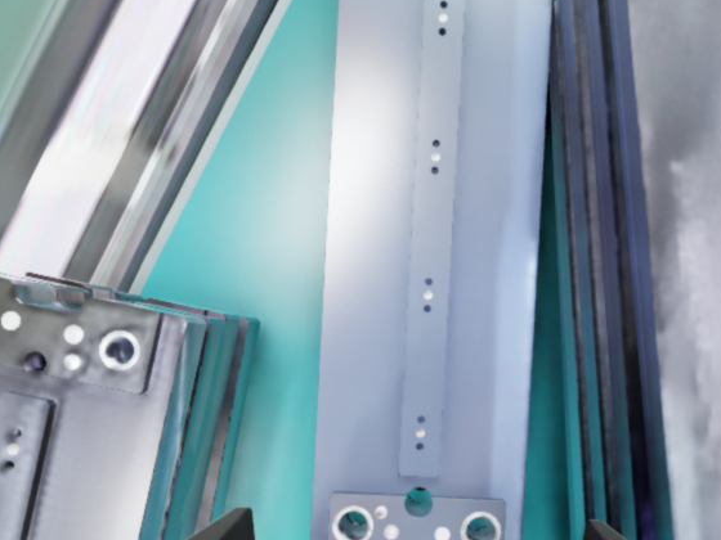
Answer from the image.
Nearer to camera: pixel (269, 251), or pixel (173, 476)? pixel (173, 476)
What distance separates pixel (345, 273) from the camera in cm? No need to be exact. 15 cm
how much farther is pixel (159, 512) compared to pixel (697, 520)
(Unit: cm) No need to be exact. 3 cm
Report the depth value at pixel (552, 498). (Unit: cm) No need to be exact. 16 cm
